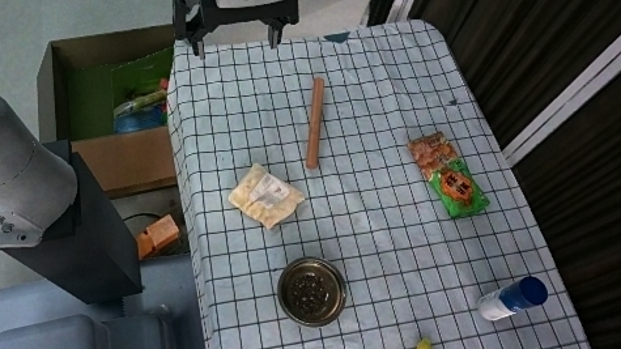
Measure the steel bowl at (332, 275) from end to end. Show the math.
Real size ~ 13.3 cm
Edges: (312, 256), (312, 328)
Size in pixels = 328 - 256 = 72 px
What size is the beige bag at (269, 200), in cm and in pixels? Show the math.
Real size ~ 12.6 cm
Edges: (242, 179), (288, 215)
Size in pixels = sqrt((288 - 242)**2 + (215 - 179)**2) = 58 px
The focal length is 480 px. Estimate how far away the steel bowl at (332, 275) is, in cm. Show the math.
Distance = focal length * real size / size in pixels = 480 * 13.3 / 72 = 88.7 cm
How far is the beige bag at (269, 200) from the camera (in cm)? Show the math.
Distance = focal length * real size / size in pixels = 480 * 12.6 / 58 = 104.3 cm
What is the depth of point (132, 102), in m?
1.525
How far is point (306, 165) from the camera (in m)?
1.055
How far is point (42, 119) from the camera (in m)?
1.549
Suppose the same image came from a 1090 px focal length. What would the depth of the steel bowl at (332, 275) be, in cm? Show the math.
Distance = focal length * real size / size in pixels = 1090 * 13.3 / 72 = 201.3 cm
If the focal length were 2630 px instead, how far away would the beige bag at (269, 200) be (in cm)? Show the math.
Distance = focal length * real size / size in pixels = 2630 * 12.6 / 58 = 571.3 cm
